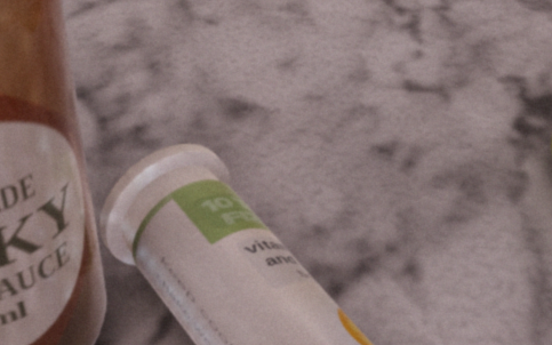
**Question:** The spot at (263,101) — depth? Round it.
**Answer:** Roughly 29 cm from the viewpoint.

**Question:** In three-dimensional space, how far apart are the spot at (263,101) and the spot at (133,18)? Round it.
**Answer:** I'd say 7 cm.

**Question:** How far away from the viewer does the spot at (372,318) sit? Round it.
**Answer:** About 22 cm.

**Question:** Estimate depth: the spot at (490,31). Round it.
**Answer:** About 33 cm.

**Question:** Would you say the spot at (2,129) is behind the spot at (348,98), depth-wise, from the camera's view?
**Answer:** nope

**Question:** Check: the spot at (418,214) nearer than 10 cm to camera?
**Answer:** nope

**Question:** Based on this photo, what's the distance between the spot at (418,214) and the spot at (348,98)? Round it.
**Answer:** Around 6 cm, point to point.

